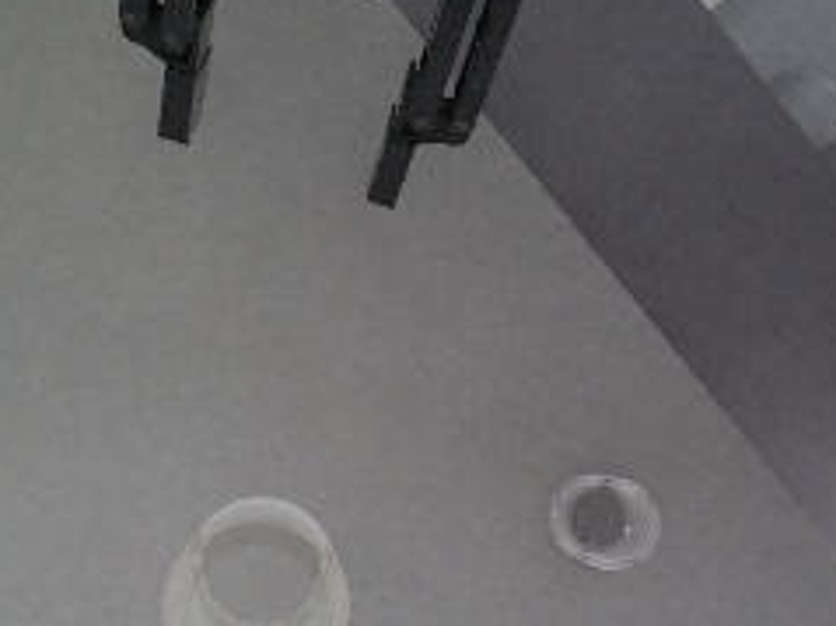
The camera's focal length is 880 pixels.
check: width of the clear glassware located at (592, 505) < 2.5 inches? Yes
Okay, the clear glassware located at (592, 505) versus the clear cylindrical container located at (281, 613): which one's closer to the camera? The clear cylindrical container
